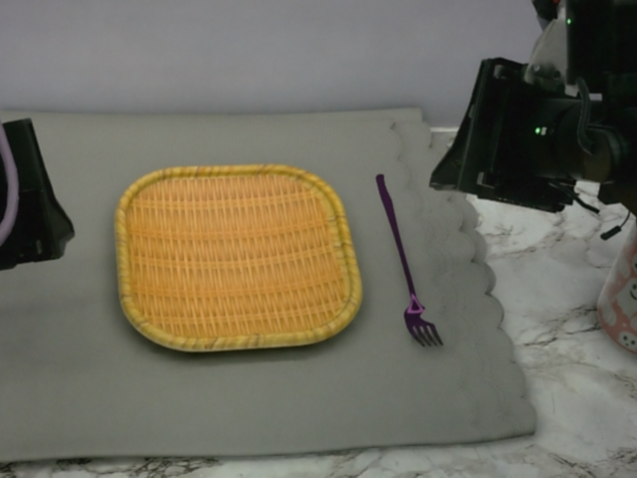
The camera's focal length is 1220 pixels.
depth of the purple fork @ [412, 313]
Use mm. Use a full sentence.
The distance between the lens and the purple fork @ [412, 313] is 1036mm.

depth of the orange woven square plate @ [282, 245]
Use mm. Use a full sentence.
The distance between the lens and the orange woven square plate @ [282, 245] is 1063mm.

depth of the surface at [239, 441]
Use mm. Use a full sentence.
The distance between the lens and the surface at [239, 441] is 930mm.

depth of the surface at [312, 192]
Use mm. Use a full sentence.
The distance between the lens and the surface at [312, 192] is 1094mm.

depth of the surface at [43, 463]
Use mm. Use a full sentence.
The distance between the lens and the surface at [43, 463] is 906mm.

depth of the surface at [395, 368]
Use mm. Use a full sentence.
The distance between the lens and the surface at [395, 368] is 996mm.

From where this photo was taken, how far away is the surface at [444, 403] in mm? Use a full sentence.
The surface at [444, 403] has a depth from the camera of 976mm.

